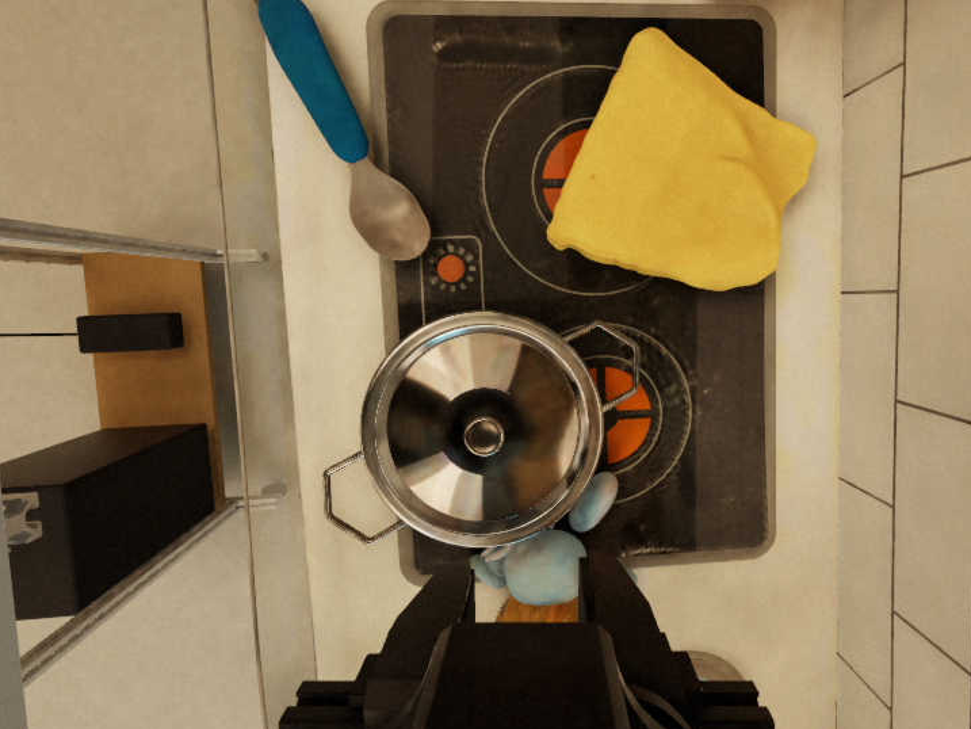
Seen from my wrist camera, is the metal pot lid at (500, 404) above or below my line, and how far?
Up 4.4 centimetres

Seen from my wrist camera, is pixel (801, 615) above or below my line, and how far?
Down 8.5 centimetres

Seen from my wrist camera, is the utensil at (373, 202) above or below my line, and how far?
Up 13.2 centimetres

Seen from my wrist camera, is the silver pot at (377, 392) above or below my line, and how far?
Up 5.0 centimetres

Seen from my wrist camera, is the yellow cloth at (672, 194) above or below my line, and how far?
Up 13.5 centimetres

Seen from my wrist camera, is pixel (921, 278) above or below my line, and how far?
Up 9.7 centimetres

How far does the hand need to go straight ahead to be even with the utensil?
7.9 centimetres

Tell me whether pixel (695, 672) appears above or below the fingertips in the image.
Below

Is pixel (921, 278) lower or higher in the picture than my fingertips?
Higher

